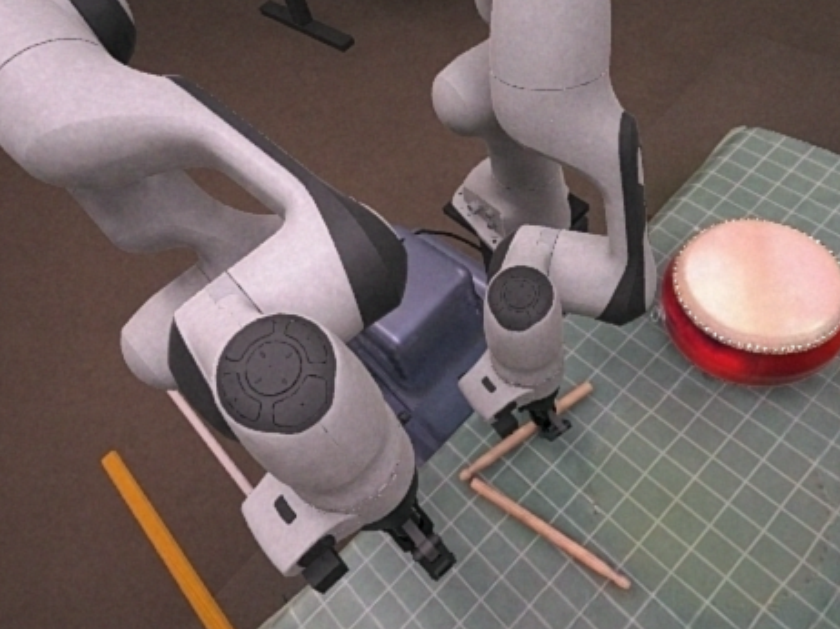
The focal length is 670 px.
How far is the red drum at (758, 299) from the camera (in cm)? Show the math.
Actual span ≈ 23.7 cm
Edges: (727, 383), (786, 225)
Apparent span = √((786 - 727)² + (383 - 225)²) = 169 px
Depth = focal length · actual span / apparent span = 670 · 23.7 / 169 = 94.0 cm
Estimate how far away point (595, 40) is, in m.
0.569
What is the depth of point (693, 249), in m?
0.944
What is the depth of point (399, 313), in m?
1.105
